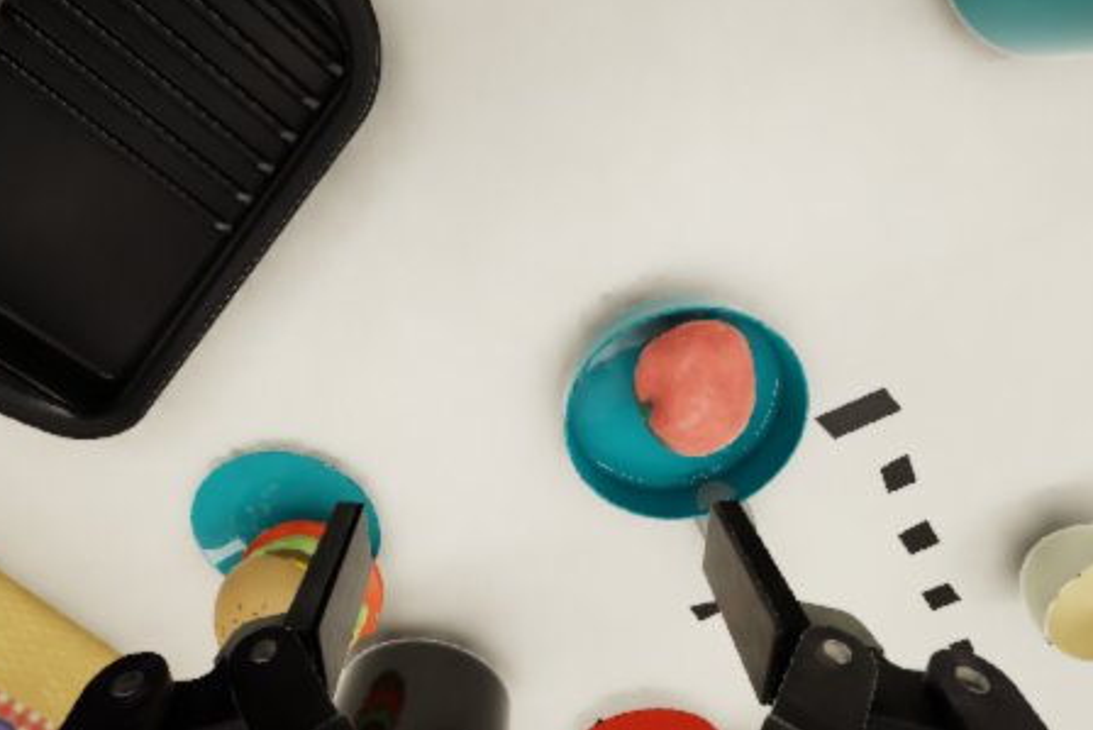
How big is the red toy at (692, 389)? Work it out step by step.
Real size ≈ 5.9 cm
Opposite edges: (692, 322), (692, 455)
Size in pixels = 455 - 322 = 133 px
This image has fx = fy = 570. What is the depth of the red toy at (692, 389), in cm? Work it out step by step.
Depth = focal length × real size / size in pixels = 570 × 5.9 / 133 = 25.3 cm
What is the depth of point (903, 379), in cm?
28.8
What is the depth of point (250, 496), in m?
0.31
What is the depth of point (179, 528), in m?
0.32
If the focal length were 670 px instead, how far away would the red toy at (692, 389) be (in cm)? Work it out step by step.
Depth = focal length × real size / size in pixels = 670 × 5.9 / 133 = 29.7 cm
